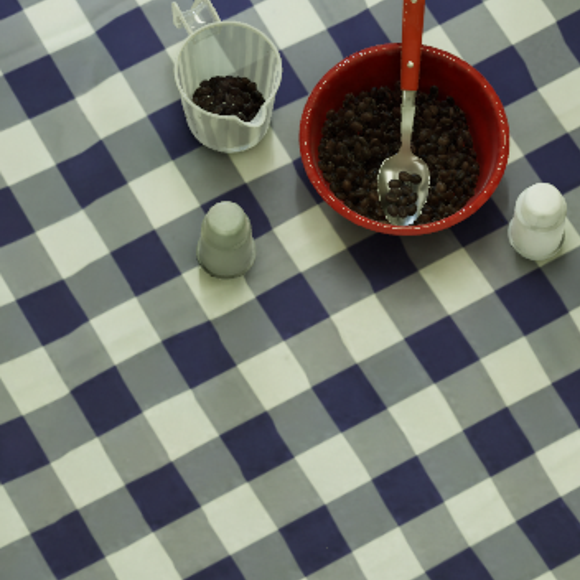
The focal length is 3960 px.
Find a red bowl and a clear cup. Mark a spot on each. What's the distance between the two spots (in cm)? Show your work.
Red bowl: at (379, 73), depth ≈ 311.4 cm
Clear cup: at (226, 53), depth ≈ 310.4 cm
Difference in the image plane ≈ 12.1 cm
Depth difference = 311.4 - 310.4 = 1.0 cm
Distance = √(difference in the image plane² + depth difference²) = √(12.1² + 1.0²) = 12.1 cm
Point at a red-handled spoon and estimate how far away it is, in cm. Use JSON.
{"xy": [412, 4], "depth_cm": 308.7}
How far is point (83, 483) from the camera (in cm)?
300.2
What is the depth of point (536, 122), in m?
3.142
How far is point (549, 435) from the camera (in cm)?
304.3
